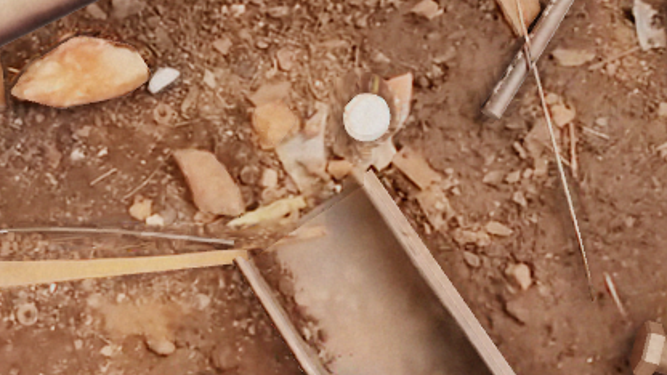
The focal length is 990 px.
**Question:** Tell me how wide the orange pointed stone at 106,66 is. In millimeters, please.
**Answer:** about 53 mm

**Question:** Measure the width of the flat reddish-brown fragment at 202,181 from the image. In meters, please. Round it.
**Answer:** about 0.03 m

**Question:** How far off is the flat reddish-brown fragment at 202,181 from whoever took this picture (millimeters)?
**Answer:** about 775 mm

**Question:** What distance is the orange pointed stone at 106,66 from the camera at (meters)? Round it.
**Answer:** about 0.78 m

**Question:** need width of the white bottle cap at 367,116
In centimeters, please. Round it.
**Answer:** about 3 cm

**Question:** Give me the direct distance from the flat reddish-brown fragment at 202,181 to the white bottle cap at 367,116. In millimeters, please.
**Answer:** about 137 mm

